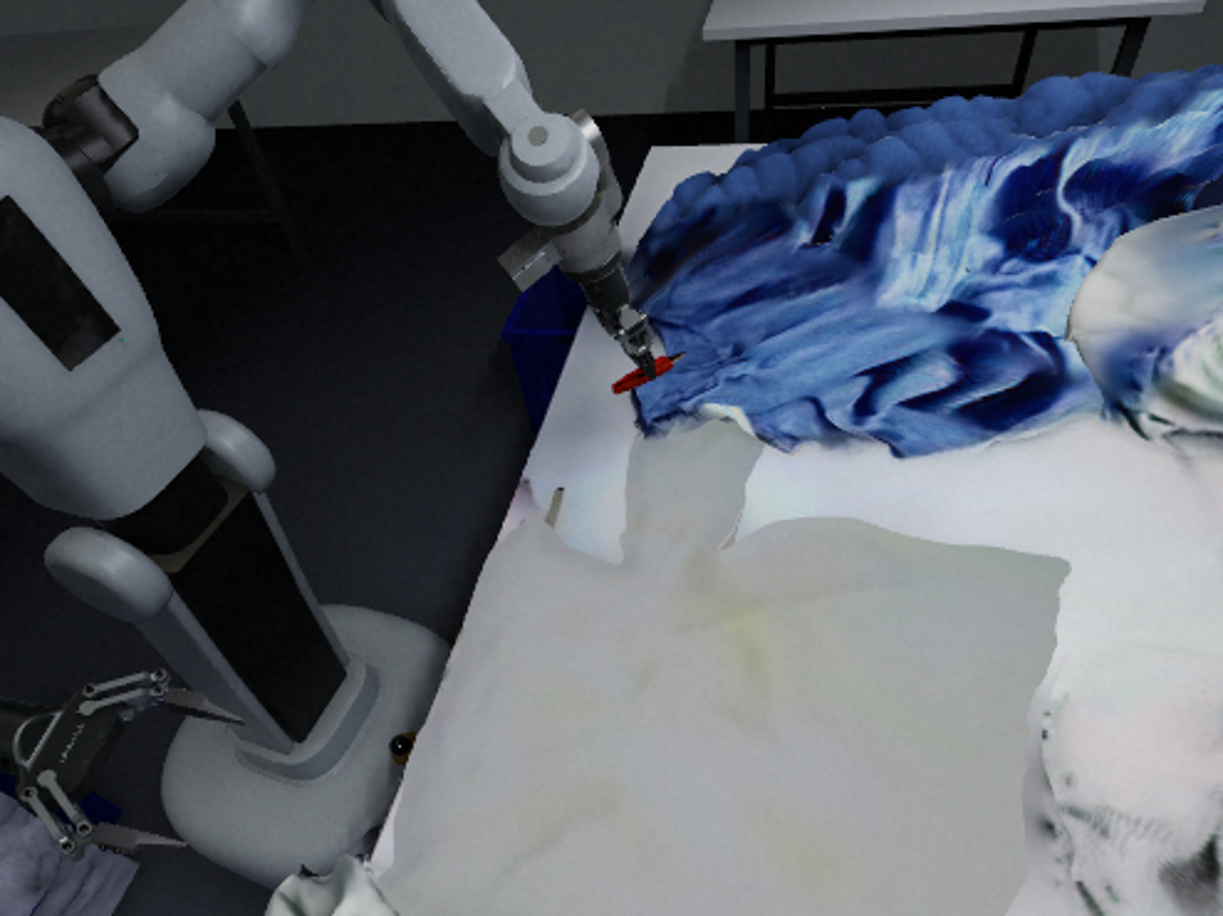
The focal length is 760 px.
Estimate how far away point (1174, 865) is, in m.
0.607
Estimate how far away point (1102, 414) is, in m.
0.954
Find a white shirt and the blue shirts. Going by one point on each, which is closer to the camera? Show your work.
White shirt: at (741, 838), depth ≈ 64.9 cm
Blue shirts: at (786, 186), depth ≈ 130.7 cm
Comparison: 64.9 < 130.7
Closer: white shirt
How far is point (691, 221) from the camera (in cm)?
132.0
